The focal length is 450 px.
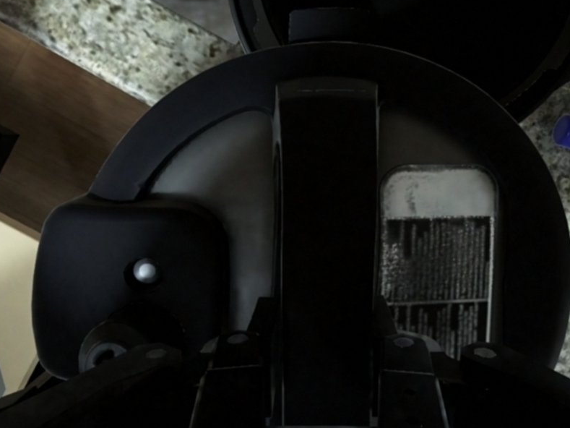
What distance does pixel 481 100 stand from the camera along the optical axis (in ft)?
0.607

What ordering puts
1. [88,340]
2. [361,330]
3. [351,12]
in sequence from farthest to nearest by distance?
[351,12] → [88,340] → [361,330]

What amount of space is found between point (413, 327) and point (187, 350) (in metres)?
0.093

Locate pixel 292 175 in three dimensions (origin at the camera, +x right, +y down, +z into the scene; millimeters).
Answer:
(3, -13, 149)

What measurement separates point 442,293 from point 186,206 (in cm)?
11.3

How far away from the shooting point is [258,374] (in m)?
0.094

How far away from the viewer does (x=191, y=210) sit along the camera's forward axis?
0.187m

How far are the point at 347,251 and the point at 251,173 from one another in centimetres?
6.6

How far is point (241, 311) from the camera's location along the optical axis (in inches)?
7.78

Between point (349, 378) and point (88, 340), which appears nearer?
point (349, 378)

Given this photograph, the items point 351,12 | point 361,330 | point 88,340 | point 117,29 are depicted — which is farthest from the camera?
point 117,29

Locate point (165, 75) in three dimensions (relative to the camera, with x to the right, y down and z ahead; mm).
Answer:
(-121, -142, 463)

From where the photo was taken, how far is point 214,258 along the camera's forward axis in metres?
0.185

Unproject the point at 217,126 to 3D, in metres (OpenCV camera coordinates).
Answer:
(-0.029, -0.038, 0.196)

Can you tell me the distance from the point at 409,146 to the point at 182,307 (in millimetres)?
113

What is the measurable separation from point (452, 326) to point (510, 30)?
260mm

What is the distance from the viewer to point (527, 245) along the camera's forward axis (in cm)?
18.6

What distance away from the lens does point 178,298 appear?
18.9 centimetres

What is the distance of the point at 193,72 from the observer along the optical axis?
1.508 feet

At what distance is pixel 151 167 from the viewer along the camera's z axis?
0.195 m

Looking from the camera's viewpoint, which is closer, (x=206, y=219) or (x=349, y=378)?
(x=349, y=378)

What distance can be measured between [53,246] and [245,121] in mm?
94

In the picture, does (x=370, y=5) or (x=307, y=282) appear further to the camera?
(x=370, y=5)
